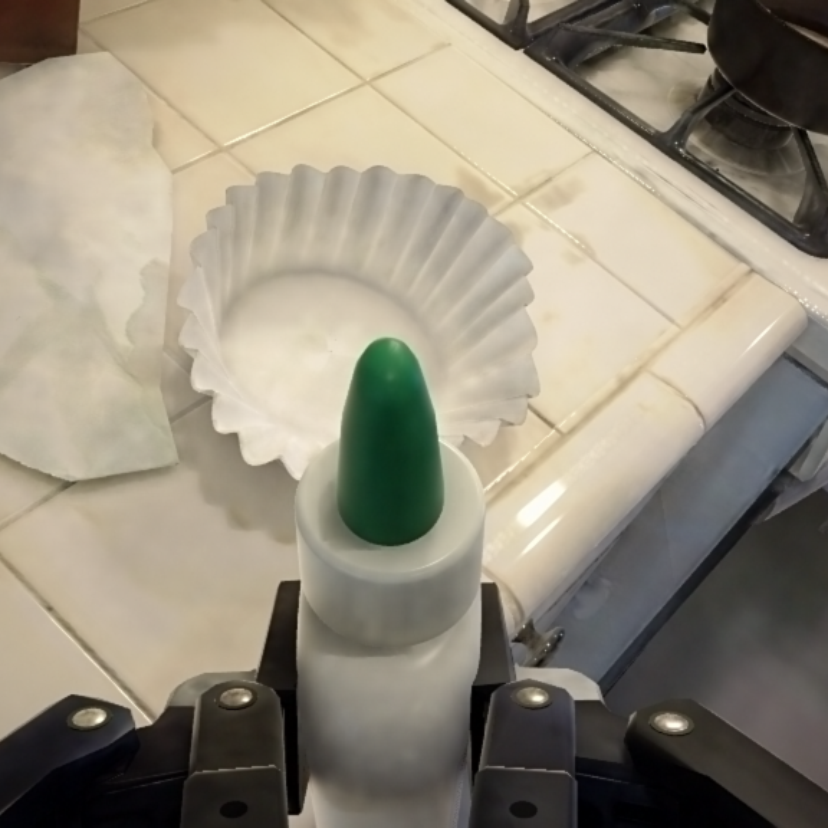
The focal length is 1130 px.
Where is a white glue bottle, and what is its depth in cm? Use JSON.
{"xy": [361, 726], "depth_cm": 15.4}
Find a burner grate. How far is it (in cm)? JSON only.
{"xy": [817, 222], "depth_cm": 65.3}
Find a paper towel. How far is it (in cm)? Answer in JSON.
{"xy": [38, 223], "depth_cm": 48.5}
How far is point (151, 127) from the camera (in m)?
0.546
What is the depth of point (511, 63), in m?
0.700
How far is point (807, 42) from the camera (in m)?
0.646
